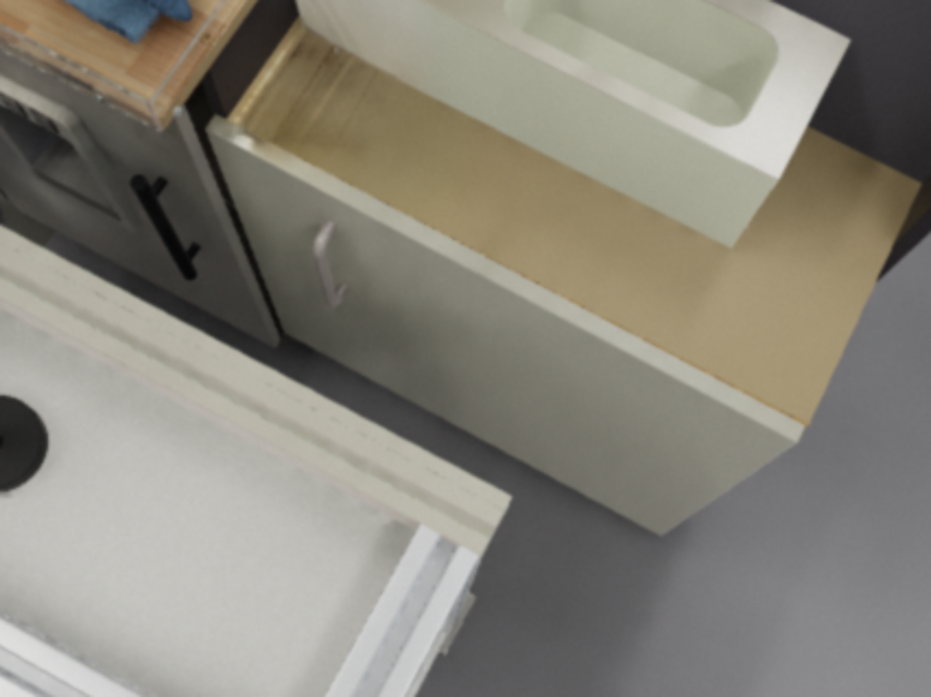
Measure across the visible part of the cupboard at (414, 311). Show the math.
Real size ~ 45.0 cm
Opposite edges: (240, 220), (737, 482)
Size in pixels = sqrt((737 - 240)**2 + (482 - 220)**2) = 562 px
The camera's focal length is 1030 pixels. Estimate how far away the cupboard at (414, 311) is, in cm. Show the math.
Distance from the camera = focal length * real size / size in pixels = 1030 * 45.0 / 562 = 82.5 cm
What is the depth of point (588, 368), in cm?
73.8
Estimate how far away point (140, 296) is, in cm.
112.8
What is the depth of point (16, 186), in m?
1.03
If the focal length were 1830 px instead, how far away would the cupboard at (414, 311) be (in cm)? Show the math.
Distance from the camera = focal length * real size / size in pixels = 1830 * 45.0 / 562 = 146.5 cm
